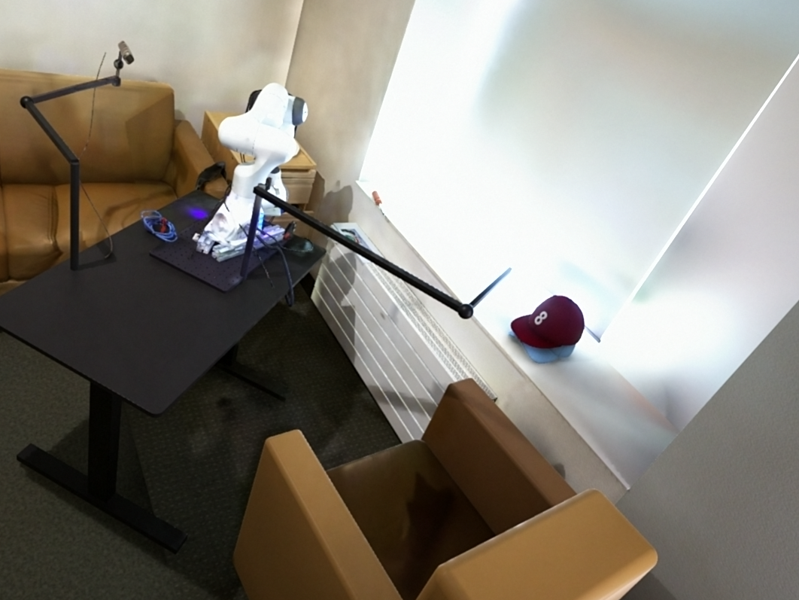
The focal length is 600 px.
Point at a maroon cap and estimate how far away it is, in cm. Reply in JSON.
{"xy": [551, 330], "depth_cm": 199.2}
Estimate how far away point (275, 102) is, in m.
2.057
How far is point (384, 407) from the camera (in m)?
2.473
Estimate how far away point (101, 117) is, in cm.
272.2
